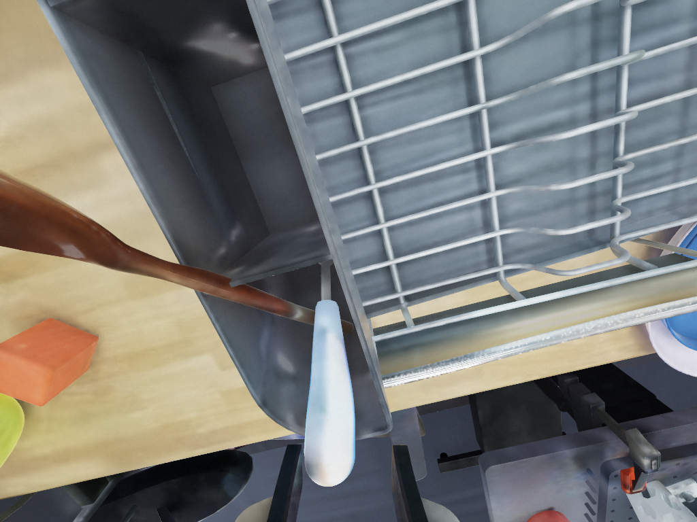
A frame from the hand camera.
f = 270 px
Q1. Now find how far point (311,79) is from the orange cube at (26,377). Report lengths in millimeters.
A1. ~357 millimeters

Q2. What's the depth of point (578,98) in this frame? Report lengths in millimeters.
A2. ~197 millimeters

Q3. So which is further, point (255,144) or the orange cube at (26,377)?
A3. the orange cube at (26,377)

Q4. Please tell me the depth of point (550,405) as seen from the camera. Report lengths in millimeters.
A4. ~1163 millimeters

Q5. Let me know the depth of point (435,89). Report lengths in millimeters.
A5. ~187 millimeters

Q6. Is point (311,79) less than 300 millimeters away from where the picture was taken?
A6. yes

